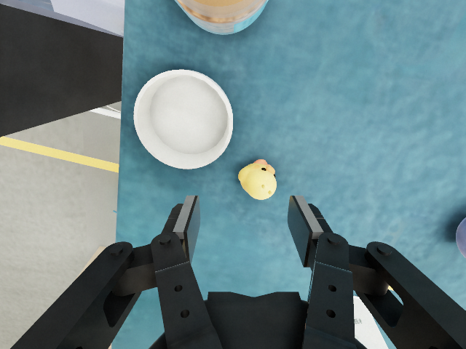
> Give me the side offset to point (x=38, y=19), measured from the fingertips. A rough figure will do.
24 centimeters to the left
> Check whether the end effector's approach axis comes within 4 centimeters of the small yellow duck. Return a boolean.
true
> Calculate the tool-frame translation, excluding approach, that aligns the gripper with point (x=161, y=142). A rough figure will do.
7 centimeters to the left / 2 centimeters up
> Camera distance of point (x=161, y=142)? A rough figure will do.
20 centimeters
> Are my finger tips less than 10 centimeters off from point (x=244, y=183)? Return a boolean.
true
